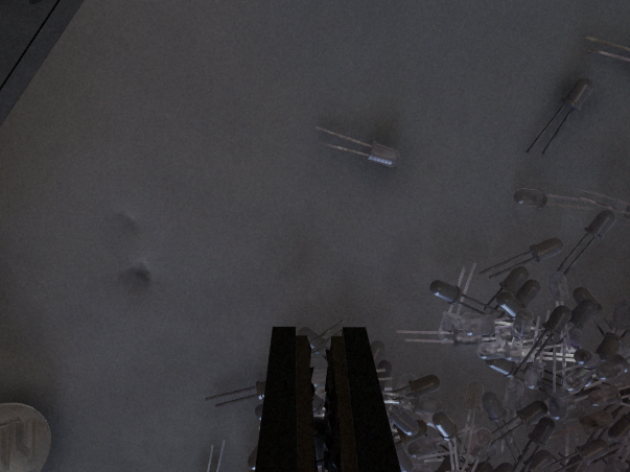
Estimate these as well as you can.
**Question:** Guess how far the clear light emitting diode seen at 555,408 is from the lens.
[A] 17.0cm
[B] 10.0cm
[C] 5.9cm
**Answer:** A

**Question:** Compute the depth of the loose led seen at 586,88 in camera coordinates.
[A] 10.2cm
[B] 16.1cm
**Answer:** B

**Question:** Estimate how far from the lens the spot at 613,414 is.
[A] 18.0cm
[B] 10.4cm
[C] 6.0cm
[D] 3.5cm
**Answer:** A

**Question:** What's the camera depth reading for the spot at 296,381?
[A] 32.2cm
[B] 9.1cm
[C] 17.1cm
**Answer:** B

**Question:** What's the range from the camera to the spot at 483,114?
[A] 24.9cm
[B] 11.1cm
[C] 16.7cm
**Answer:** C

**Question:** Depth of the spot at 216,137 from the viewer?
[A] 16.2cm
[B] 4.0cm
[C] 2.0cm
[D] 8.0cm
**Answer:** A

